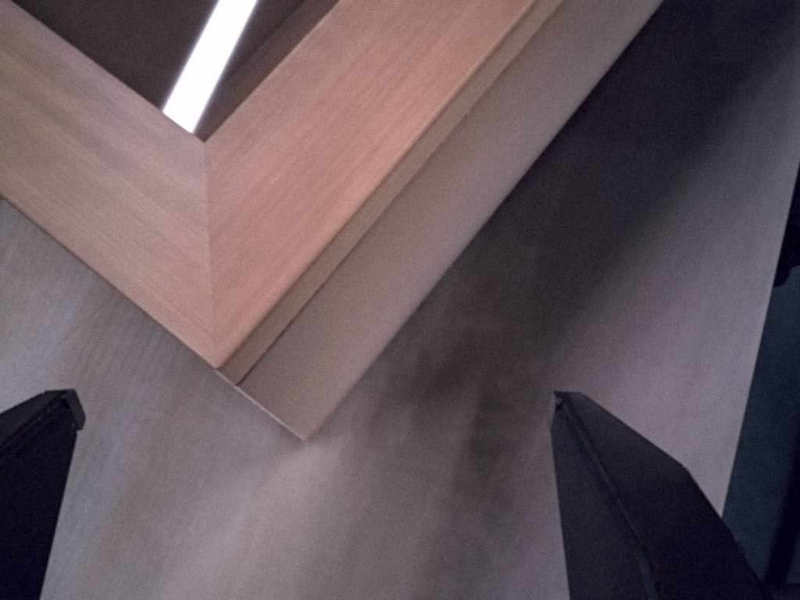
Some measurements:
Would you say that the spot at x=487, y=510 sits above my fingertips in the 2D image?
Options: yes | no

no

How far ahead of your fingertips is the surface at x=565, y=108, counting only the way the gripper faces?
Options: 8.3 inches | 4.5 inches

4.5 inches

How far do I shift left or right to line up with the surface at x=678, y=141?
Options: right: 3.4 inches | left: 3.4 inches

right: 3.4 inches

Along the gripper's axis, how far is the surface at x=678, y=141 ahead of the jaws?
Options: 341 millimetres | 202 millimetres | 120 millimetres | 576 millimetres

120 millimetres

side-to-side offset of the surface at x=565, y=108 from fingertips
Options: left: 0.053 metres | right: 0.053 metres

right: 0.053 metres

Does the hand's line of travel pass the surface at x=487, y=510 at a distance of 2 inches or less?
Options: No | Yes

No

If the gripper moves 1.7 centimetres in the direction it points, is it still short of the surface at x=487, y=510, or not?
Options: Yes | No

Yes

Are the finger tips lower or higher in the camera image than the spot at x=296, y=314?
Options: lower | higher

lower

